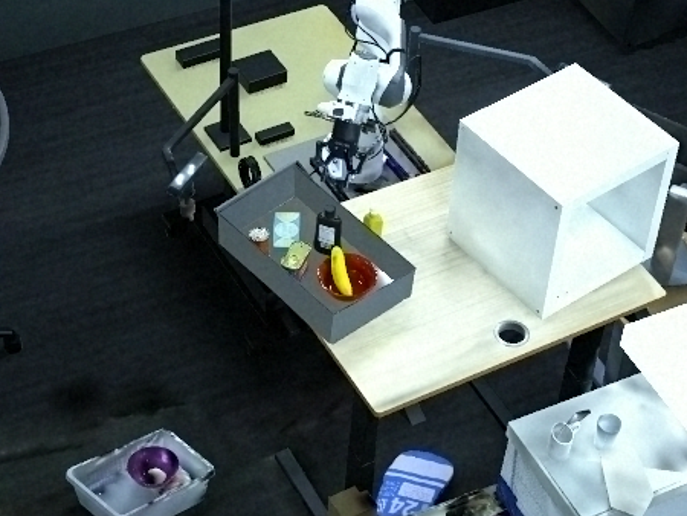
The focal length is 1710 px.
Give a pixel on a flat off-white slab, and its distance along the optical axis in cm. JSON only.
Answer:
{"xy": [622, 463], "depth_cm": 422.9}

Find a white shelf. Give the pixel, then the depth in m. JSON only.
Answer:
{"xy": [579, 211], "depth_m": 4.739}

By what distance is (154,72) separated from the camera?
17.942 feet

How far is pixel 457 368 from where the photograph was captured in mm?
4366

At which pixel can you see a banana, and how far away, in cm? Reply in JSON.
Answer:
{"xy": [342, 284], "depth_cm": 449.7}

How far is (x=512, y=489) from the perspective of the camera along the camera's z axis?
4.435m

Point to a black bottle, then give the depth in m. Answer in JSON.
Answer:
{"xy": [328, 229], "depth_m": 4.555}

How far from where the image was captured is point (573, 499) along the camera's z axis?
415.5 cm

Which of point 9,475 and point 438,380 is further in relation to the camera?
point 9,475

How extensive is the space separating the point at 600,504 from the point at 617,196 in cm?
91.1

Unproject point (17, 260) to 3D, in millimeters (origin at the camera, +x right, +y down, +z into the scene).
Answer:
(-1137, 8, 5971)

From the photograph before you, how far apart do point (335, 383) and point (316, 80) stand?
1.000 m

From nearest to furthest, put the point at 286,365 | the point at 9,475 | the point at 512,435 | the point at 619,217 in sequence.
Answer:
1. the point at 512,435
2. the point at 619,217
3. the point at 9,475
4. the point at 286,365

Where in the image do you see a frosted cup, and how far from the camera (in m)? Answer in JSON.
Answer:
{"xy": [603, 429], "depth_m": 4.267}

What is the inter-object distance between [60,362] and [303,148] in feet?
3.727

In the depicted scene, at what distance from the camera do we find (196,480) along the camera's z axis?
203.50 inches

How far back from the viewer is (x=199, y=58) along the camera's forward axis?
17.991 feet

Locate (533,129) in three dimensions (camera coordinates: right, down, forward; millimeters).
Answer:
(488, -331, 4402)

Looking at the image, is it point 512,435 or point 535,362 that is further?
point 535,362

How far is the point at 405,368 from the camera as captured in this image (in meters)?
4.357

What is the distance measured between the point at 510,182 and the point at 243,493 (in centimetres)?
153.2

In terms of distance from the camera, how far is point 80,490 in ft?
16.874
